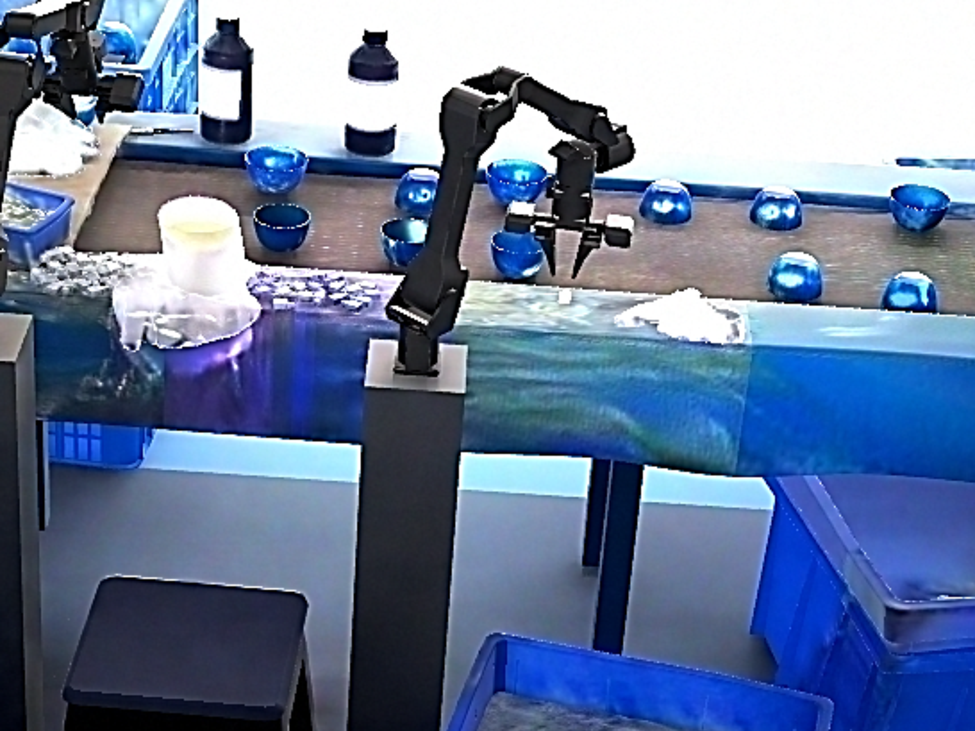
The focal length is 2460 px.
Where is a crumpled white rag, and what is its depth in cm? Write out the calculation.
Pixel: (709, 324)
Edge pixels: (641, 304), (744, 325)
Span in pixels = sqrt((744 - 641)**2 + (325 - 304)**2) = 105 px
Real span ~ 16.0 cm
Depth = focal length * real span / span in pixels = 2460 * 16.0 / 105 = 374.9 cm
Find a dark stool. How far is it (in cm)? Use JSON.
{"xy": [216, 653], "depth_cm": 340.3}
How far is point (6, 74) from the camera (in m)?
3.39
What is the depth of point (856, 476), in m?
4.22
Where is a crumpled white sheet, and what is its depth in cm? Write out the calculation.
Pixel: (175, 313)
Edge pixels: (112, 305), (249, 294)
Span in pixels = sqrt((249 - 112)**2 + (305 - 294)**2) = 137 px
Real span ~ 19.8 cm
Depth = focal length * real span / span in pixels = 2460 * 19.8 / 137 = 355.5 cm
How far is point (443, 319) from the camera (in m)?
3.40
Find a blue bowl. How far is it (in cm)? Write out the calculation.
Pixel: (286, 172)
Edge pixels: (248, 169), (305, 169)
Span in pixels = 305 - 248 = 57 px
Real span ~ 9.0 cm
Depth = focal length * real span / span in pixels = 2460 * 9.0 / 57 = 388.4 cm
